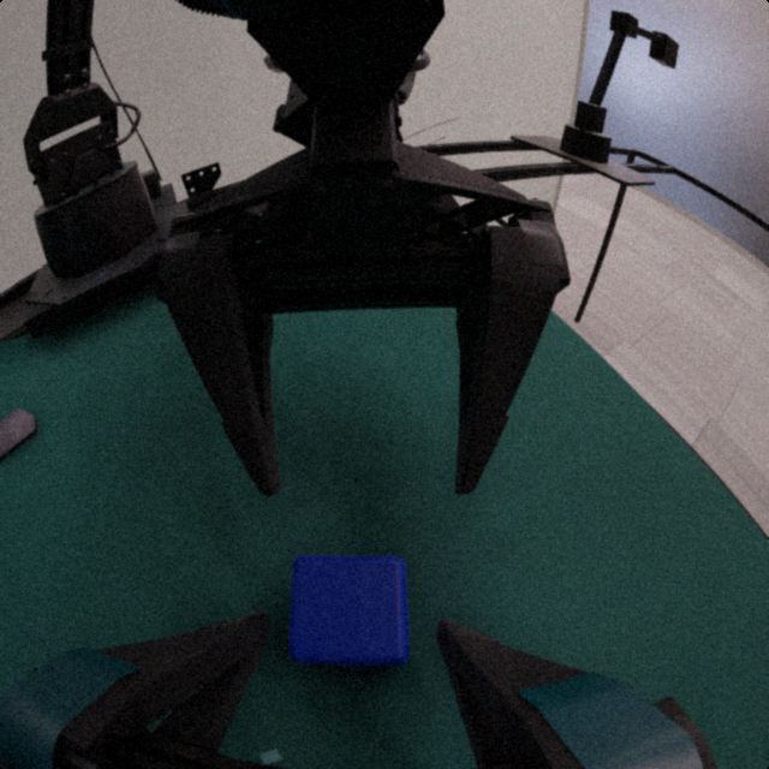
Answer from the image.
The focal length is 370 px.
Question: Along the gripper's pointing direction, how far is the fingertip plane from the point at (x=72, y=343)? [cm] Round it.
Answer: 15

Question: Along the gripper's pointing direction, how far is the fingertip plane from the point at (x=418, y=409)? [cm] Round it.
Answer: 10

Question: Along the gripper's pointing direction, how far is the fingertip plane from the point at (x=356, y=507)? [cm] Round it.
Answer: 6

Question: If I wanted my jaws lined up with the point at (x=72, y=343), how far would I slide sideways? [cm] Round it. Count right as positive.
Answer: -28

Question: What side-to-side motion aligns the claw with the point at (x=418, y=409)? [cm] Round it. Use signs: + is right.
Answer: 3

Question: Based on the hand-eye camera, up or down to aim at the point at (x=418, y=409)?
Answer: up

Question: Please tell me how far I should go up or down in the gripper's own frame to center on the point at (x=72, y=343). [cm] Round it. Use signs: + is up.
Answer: 12

